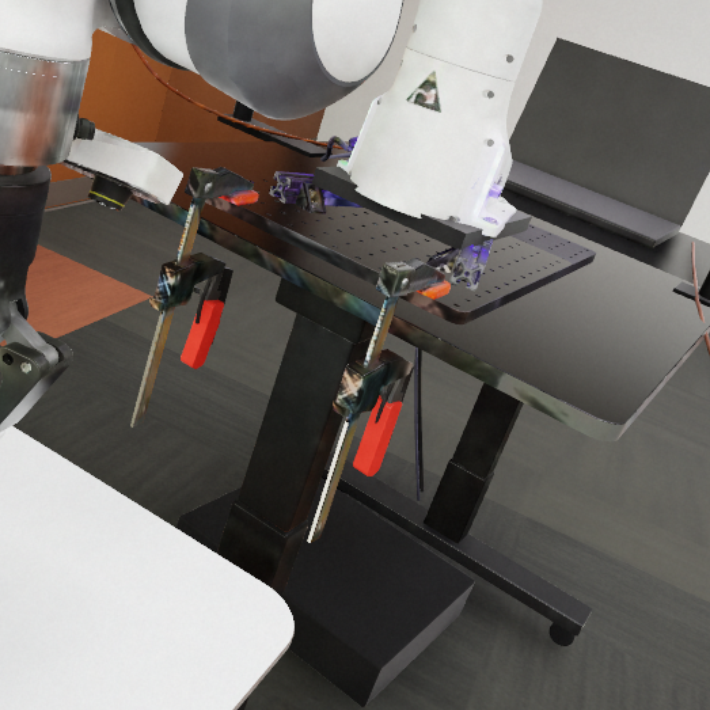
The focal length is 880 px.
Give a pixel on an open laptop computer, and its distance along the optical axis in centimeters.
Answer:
(599, 122), 157.2 centimeters

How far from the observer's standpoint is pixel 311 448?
0.88 metres

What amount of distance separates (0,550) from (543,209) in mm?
1014

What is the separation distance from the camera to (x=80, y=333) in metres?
2.25

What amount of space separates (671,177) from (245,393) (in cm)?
115.7

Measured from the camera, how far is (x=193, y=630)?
55.3cm

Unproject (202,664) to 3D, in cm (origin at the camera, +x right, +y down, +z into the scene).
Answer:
(-9.3, 18.6, 53.0)

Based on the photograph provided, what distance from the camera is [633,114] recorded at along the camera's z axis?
1.55m

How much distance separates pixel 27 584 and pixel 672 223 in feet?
4.19

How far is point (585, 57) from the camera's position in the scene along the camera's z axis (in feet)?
5.19

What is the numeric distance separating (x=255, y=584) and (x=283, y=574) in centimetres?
35.7

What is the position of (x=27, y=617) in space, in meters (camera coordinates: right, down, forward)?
(-0.196, 0.156, 0.518)

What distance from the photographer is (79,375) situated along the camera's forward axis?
205.2 centimetres

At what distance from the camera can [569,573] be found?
1.97 meters

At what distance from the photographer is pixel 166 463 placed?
1.84 metres
